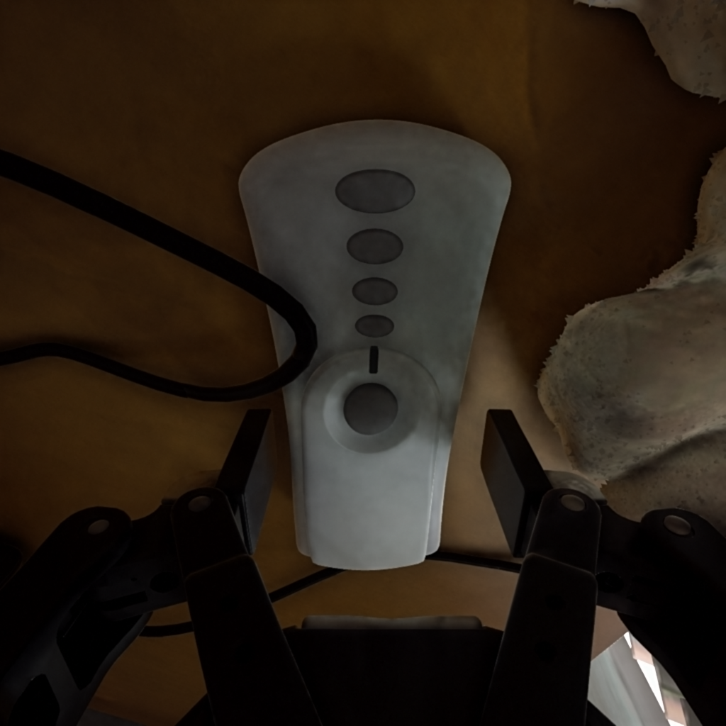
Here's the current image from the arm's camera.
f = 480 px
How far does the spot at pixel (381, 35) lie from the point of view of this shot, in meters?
~0.115 m
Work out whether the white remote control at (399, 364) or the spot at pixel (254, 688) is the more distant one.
the white remote control at (399, 364)
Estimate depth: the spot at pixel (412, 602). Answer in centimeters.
~20.2 cm
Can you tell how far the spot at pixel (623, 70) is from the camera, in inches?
~4.7 in
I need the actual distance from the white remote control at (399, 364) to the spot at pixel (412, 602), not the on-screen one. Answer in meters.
~0.133 m
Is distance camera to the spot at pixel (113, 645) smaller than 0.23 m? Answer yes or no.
yes
